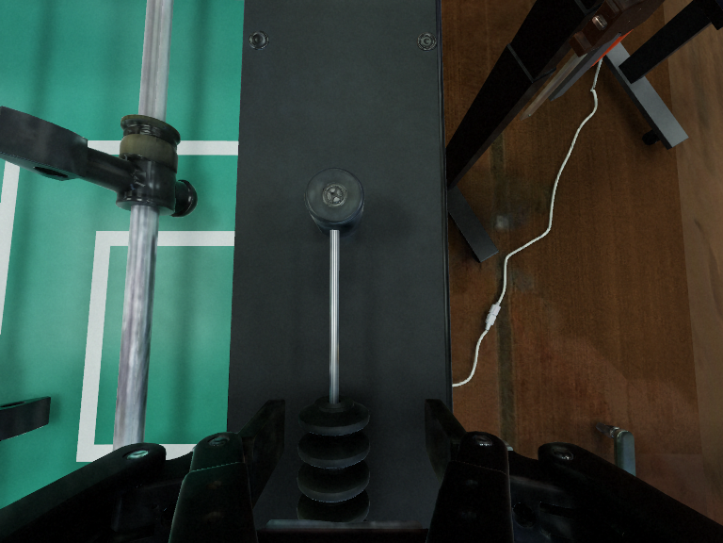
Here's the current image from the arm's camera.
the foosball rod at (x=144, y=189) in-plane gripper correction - 13.5 centimetres to the left, 12.1 centimetres up.
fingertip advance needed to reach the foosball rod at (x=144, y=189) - 4.6 centimetres.
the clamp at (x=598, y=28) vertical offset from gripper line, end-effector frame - 29.8 centimetres up.
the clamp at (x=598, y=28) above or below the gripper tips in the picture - Above.
